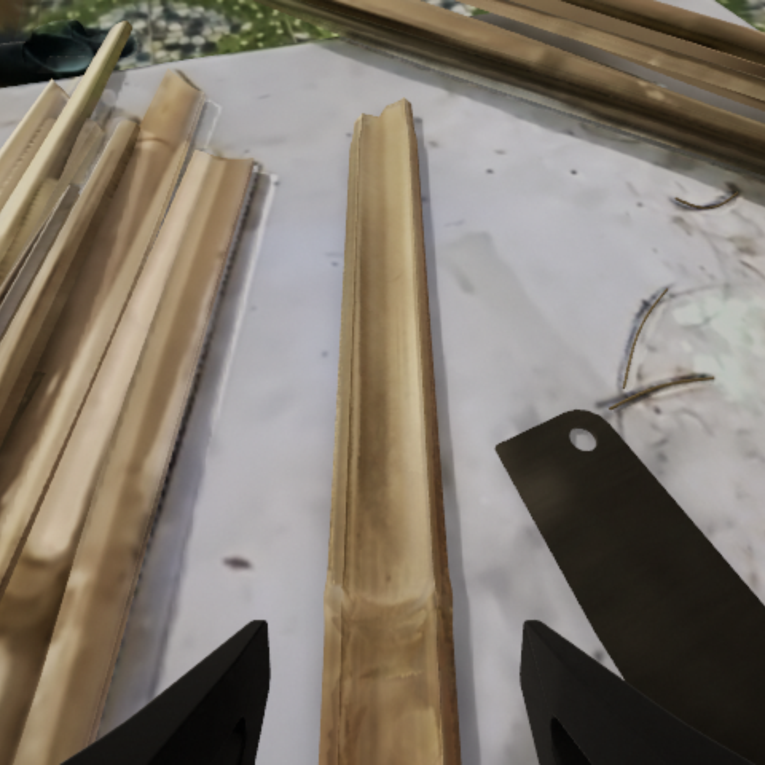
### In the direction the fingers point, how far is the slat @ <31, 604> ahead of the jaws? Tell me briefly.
0.047 m along the approach axis.

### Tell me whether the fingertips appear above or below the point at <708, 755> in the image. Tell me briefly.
In the image, the fingertips are above the point at <708, 755>.

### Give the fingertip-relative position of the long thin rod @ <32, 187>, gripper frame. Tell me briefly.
Travel 0.184 m left, 0.121 m up and 0.169 m forward.

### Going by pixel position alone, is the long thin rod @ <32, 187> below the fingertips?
No.

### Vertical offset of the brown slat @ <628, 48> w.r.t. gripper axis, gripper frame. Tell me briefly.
Target offset 0.205 m up.

